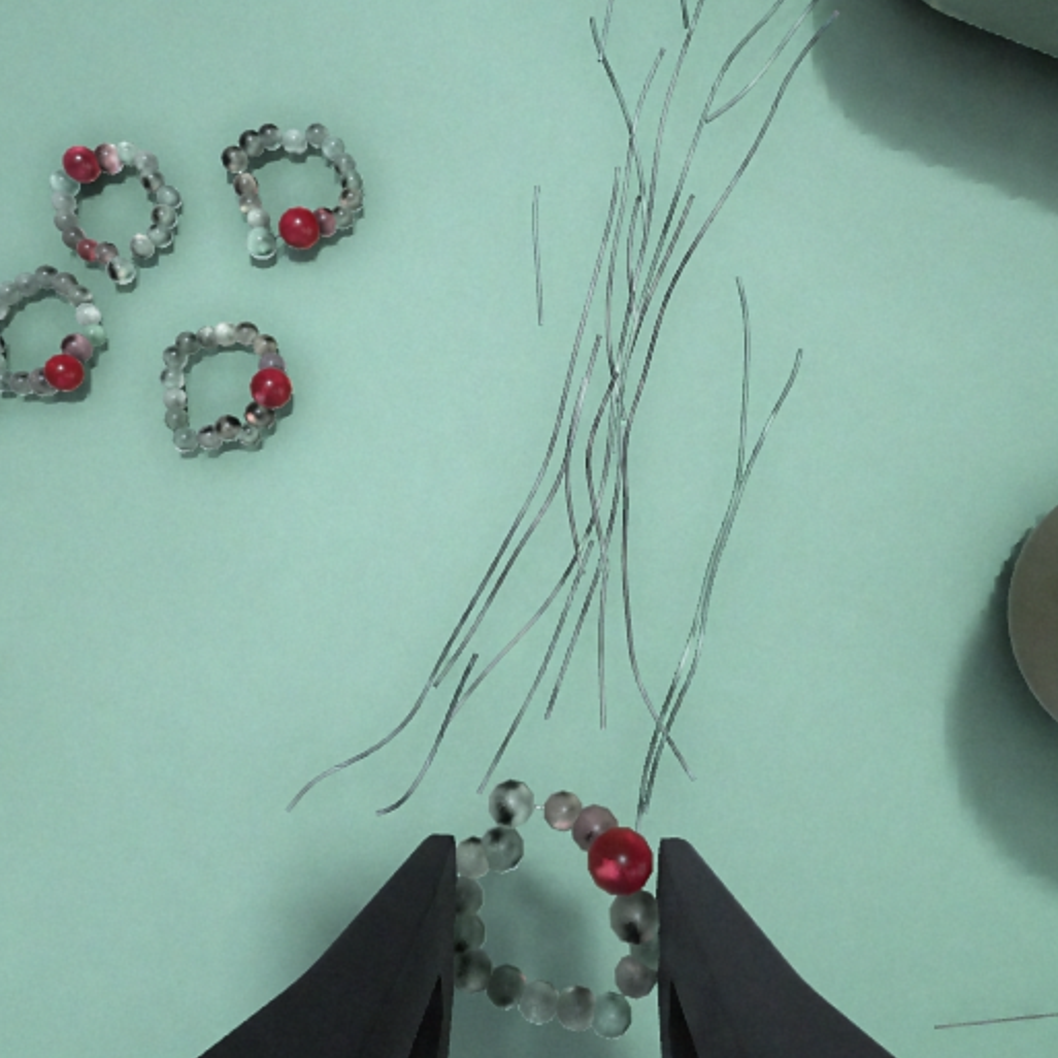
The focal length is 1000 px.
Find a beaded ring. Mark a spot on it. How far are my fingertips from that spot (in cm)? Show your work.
Where the fingertips would meet: pixel (556, 879), depth ≈ 11.4 cm
Beaded ring: pixel (607, 861), depth ≈ 10.9 cm
Ahead = object depth − fingertip depth = 10.9 − 11.4 = -0.5 cm
Right of the fingertips ≈ 0.6 cm
Down from the fingertips ≈ -0.4 cm
Straight-line distance = √(ahead² + right² + down²) = √((-0.5)² + 0.6² + (-0.4)²) = 0.9 cm
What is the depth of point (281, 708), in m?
0.194
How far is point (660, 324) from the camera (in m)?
0.199
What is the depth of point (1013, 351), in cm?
19.9
